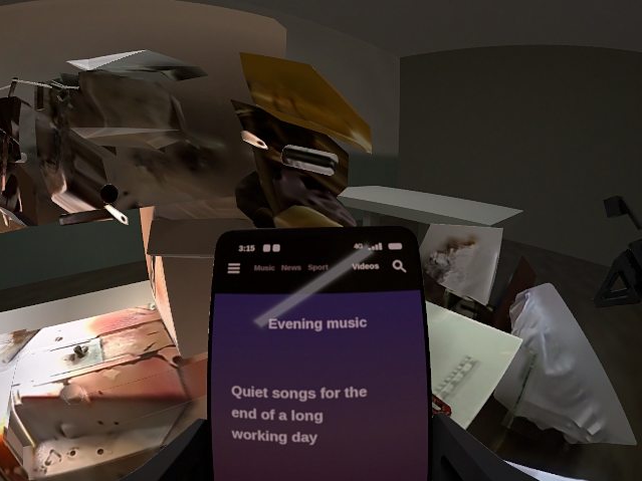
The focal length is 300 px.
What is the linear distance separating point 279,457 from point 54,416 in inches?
7.18

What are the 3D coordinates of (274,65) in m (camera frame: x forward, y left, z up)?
(0.127, 0.022, 0.084)

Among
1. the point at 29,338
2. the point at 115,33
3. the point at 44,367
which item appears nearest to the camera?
the point at 115,33

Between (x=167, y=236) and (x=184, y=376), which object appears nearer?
(x=167, y=236)

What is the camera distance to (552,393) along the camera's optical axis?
65.8 centimetres

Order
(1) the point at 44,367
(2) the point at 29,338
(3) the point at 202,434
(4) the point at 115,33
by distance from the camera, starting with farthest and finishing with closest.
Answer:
(2) the point at 29,338 > (1) the point at 44,367 > (4) the point at 115,33 > (3) the point at 202,434

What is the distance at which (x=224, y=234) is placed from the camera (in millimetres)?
107

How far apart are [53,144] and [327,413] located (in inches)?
6.37

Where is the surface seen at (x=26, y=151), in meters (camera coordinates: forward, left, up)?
(0.097, 0.152, 0.046)

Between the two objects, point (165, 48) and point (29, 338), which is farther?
point (29, 338)

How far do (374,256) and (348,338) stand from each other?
0.030m

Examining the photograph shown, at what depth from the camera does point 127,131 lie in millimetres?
104

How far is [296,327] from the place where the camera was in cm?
9.4

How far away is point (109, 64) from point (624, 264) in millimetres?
492

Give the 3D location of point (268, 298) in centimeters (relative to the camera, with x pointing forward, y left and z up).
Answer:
(9.8, 1.7, -1.9)

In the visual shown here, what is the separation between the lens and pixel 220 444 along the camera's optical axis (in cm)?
7.9

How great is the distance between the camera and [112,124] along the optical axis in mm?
102

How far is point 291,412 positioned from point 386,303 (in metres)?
0.047

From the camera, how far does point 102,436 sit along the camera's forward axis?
5.53 inches

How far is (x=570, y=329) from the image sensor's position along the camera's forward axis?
632 millimetres

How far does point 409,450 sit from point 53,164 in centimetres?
18.8

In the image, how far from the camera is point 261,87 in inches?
5.25

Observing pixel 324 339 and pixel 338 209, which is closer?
pixel 324 339
